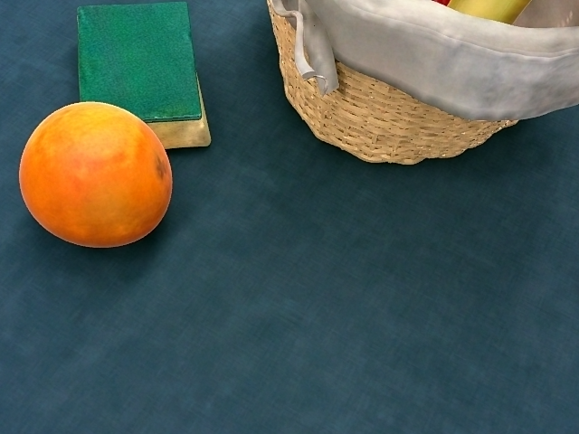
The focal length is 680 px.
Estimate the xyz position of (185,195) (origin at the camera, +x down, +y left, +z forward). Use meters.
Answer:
(-0.012, 0.061, 0.396)

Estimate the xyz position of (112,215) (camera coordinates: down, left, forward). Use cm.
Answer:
(-0.1, 8.4, 32.6)

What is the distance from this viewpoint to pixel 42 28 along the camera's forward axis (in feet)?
1.49

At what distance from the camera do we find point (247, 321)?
360mm

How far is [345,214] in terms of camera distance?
15.74 inches

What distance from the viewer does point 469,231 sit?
15.81 inches

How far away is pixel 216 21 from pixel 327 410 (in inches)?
10.87

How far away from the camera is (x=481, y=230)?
1.322 feet

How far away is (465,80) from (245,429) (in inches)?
7.74

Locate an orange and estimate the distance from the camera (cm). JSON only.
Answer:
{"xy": [95, 167], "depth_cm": 31.7}

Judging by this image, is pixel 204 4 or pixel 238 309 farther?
pixel 204 4

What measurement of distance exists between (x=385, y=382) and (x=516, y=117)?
5.86 inches

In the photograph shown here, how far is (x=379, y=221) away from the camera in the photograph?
1.310ft

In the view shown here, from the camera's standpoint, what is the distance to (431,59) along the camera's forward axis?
1.017ft

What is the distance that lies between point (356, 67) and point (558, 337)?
0.18 m

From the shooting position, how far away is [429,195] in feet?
1.35

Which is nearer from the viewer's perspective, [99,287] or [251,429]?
[251,429]

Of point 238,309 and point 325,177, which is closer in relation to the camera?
point 238,309
